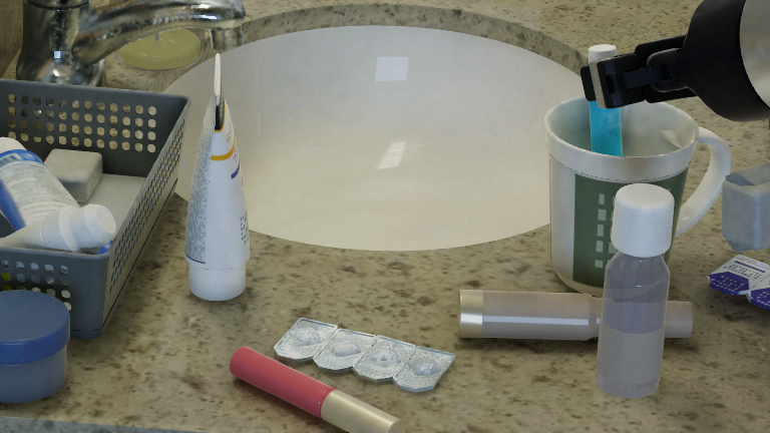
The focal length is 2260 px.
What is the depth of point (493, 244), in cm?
143.2
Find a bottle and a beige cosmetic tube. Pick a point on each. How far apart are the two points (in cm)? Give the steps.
Bottle: at (632, 277), depth: about 123.8 cm
Beige cosmetic tube: at (549, 310), depth: about 130.9 cm
Gap across the image: about 4.5 cm
Depth gap = 130.9 - 123.8 = 7.1 cm
Total distance = sqrt(gap across the image^2 + depth gap^2) = sqrt(4.5^2 + 7.1^2) = 8.4 cm
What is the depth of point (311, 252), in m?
1.414
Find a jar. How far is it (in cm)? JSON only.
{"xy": [45, 375], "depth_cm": 124.2}
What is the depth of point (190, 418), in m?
1.235
